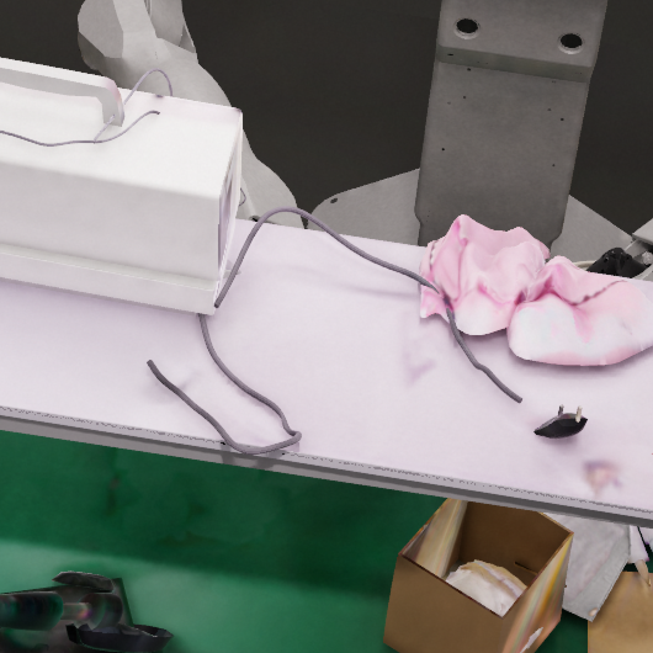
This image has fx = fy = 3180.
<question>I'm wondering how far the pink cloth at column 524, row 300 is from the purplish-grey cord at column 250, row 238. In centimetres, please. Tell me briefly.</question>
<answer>I'd say 28 cm.</answer>
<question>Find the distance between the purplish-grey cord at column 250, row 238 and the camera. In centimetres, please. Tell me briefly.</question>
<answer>It's 314 cm away.</answer>
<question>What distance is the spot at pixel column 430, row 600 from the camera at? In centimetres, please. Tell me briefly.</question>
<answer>Maybe 337 cm.</answer>
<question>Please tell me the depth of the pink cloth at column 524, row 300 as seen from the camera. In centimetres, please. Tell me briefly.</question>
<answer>The pink cloth at column 524, row 300 sits about 313 cm away.</answer>
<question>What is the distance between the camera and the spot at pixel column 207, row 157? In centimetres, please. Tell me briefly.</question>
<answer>I'd say 298 cm.</answer>
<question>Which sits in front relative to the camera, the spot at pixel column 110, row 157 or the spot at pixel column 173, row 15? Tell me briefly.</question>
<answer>Looks like the spot at pixel column 110, row 157.</answer>
